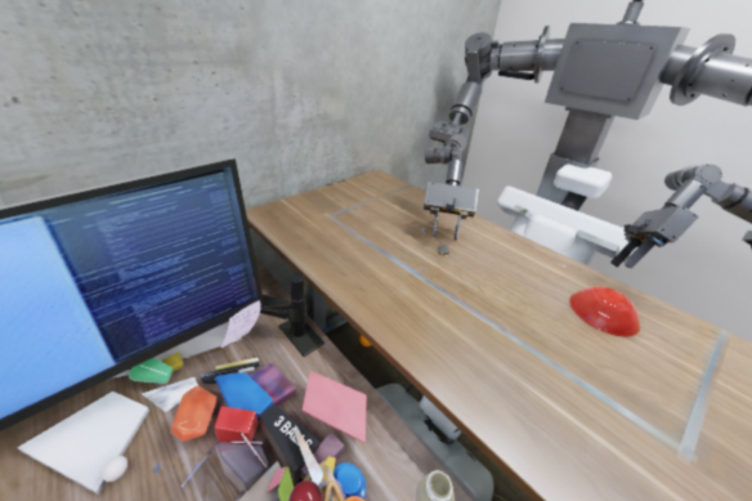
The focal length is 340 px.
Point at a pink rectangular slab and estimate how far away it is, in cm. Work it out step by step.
Pixel: (321, 398)
Edge pixels: (306, 389), (365, 419)
Span in pixels = sqrt((365 - 306)^2 + (419 - 389)^2) = 66 px
Real span: about 14.0 cm
Depth = focal length * real span / span in pixels = 340 * 14.0 / 66 = 72.1 cm
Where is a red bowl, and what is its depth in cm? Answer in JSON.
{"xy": [616, 317], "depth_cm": 82.3}
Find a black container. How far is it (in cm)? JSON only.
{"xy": [278, 439], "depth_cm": 65.7}
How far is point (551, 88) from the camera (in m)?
1.35
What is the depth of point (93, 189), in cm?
55.9
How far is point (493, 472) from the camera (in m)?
1.32
